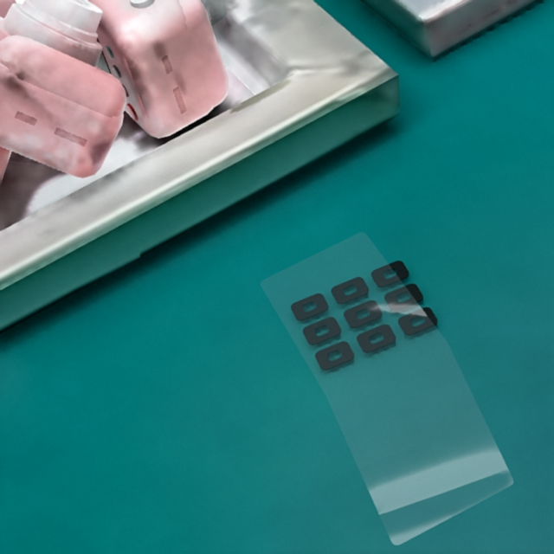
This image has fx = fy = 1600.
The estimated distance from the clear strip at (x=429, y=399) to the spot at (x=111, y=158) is 17.0 cm.
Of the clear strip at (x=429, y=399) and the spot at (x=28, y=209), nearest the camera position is the clear strip at (x=429, y=399).
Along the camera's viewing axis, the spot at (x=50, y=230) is 52.3 cm out.
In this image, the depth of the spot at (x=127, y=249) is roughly 52.8 cm.
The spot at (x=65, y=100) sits 51.1 cm from the camera.
